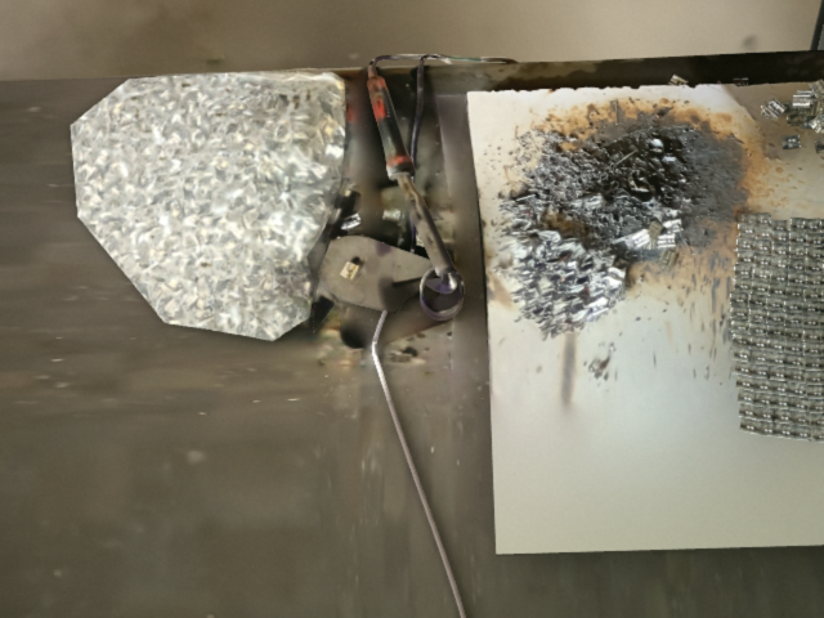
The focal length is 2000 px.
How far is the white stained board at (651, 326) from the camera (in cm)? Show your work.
Actual size ~ 49.6 cm
Opposite edges: (643, 86), (660, 550)
Apparent size = sqrt((660 - 643)**2 + (550 - 86)**2) = 464 px
Depth = focal length * actual size / apparent size = 2000 * 49.6 / 464 = 213.8 cm
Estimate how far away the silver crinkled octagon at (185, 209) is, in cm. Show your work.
Actual size ~ 27.2 cm
Opposite edges: (77, 216), (334, 201)
Apparent size = sqrt((334 - 77)**2 + (216 - 201)**2) = 257 px
Depth = focal length * actual size / apparent size = 2000 * 27.2 / 257 = 211.7 cm
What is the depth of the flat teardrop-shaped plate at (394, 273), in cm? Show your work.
Actual size ~ 7.0 cm
Opposite edges: (381, 311), (404, 250)
Apparent size = sqrt((404 - 381)**2 + (311 - 250)**2) = 65 px
Depth = focal length * actual size / apparent size = 2000 * 7.0 / 65 = 215.4 cm
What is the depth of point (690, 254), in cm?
205.8
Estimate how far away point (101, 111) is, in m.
2.143
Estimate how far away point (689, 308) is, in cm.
203.9
